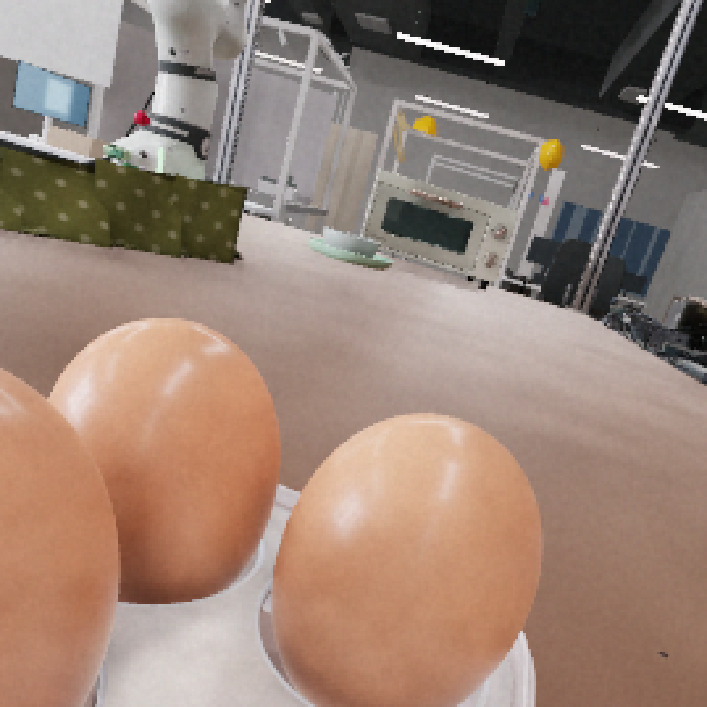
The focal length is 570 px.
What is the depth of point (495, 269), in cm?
143.8
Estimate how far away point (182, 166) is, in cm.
110.4
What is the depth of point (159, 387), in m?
0.090
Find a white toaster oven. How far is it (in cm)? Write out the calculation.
Position in the image: (448, 235)
Edge pixels: (368, 206), (504, 252)
Apparent span = √((504 − 368)² + (252 − 206)²) = 144 px
True span ≈ 35.6 cm
Distance from the camera = focal length × true span / apparent span = 570 × 35.6 / 144 = 140.9 cm
